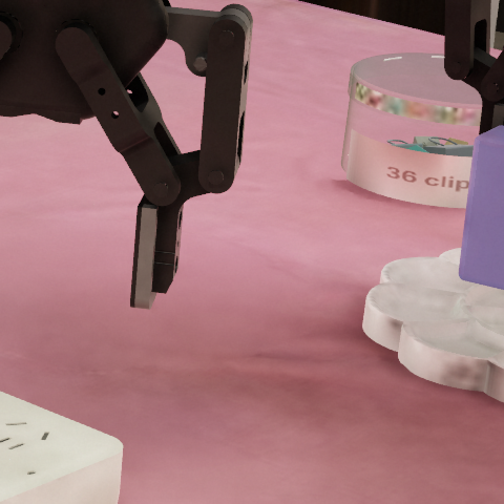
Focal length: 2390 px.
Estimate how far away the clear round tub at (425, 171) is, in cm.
131.8
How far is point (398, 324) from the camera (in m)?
1.036
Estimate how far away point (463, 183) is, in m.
1.244
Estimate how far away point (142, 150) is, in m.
0.794
